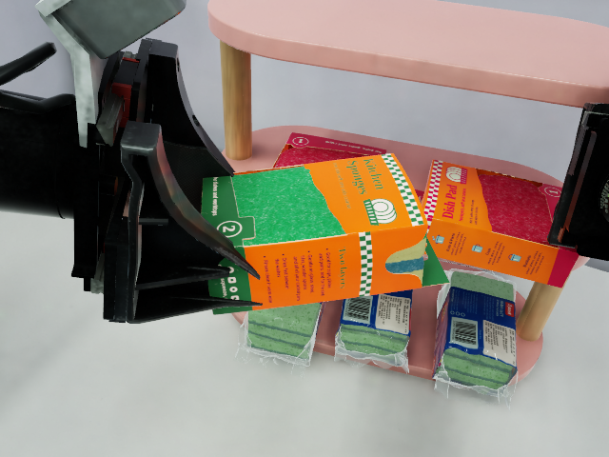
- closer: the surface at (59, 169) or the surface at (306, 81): surface at (59, 169)
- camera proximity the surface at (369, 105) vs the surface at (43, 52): surface at (43, 52)
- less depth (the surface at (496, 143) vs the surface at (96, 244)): surface at (96, 244)
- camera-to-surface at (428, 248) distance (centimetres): 31.8
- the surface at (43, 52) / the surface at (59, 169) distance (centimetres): 5.0
